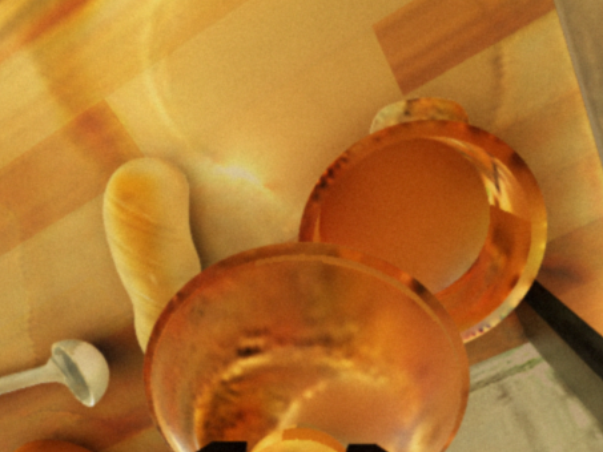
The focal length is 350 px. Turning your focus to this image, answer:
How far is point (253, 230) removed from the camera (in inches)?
6.50

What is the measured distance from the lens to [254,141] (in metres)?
0.154

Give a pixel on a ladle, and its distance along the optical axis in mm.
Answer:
(80,379), 190 mm

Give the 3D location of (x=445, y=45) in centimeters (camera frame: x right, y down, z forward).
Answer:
(5.8, -7.1, 13.7)

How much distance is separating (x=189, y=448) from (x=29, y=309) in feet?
0.502

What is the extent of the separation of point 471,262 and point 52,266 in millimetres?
201

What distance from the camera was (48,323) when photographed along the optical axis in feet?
0.621

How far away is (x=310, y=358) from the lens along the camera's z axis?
0.071 m

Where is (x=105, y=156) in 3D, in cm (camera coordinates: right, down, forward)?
(-8.4, -3.0, 16.2)

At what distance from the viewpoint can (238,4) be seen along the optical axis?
14.0cm

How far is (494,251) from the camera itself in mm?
143

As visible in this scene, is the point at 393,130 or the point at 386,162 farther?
the point at 386,162

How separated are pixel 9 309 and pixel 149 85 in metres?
0.137

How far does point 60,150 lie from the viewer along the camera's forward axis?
16.3cm

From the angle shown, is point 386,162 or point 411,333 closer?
point 411,333

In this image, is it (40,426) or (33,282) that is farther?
(40,426)

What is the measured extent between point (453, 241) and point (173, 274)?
0.407 feet

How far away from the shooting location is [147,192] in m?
0.140
